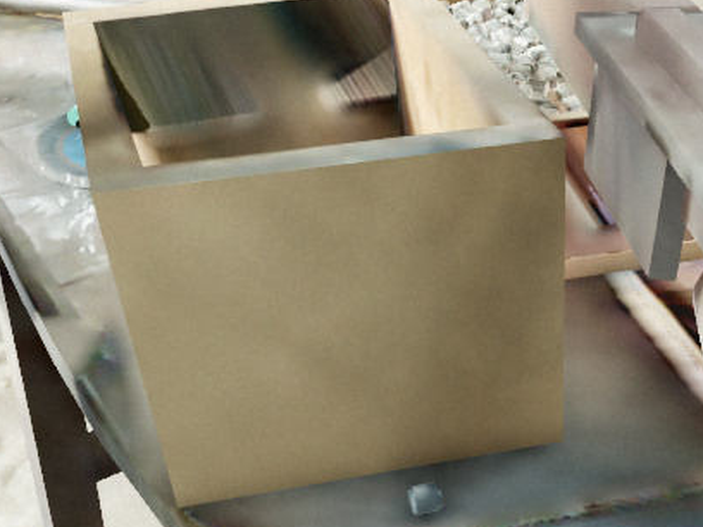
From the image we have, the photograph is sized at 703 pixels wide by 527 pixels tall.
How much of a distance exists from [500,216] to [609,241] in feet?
0.51

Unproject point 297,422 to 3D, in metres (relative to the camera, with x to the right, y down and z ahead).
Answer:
(-0.018, 0.054, 0.382)

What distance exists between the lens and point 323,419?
15.13 inches

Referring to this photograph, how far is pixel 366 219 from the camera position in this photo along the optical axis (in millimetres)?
342

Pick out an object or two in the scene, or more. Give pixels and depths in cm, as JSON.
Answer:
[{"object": "small wooden box", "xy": [324, 264], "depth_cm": 34.8}, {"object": "grey metal rod", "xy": [11, 0], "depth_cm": 75.3}]

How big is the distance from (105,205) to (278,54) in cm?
15.0

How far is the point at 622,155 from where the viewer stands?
0.952 ft

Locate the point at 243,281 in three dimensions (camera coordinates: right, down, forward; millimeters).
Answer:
(-33, 5, 345)

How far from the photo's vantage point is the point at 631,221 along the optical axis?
288 mm

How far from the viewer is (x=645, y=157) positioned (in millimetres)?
274

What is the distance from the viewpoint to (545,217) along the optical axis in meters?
0.36

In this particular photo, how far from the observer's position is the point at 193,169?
1.073ft

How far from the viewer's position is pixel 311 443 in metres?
0.39

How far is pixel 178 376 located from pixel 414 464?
3.84 inches

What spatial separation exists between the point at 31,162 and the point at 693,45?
408 mm
